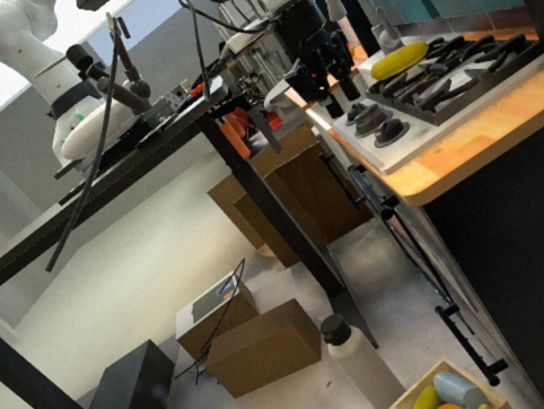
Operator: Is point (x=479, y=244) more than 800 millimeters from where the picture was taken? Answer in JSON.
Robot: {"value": false}
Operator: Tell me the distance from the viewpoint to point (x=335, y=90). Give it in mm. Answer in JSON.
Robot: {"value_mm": 1104}
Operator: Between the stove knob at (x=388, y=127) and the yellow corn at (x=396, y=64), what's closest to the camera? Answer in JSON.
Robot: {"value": "stove knob"}
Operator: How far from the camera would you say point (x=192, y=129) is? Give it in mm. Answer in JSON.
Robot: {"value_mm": 1196}
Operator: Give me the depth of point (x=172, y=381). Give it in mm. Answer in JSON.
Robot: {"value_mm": 1601}
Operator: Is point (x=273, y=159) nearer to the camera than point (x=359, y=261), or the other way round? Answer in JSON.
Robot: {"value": "point (x=359, y=261)"}
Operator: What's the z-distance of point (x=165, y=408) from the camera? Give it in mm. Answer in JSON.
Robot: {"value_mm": 1471}
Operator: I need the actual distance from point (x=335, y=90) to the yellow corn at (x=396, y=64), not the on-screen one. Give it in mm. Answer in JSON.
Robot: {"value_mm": 439}
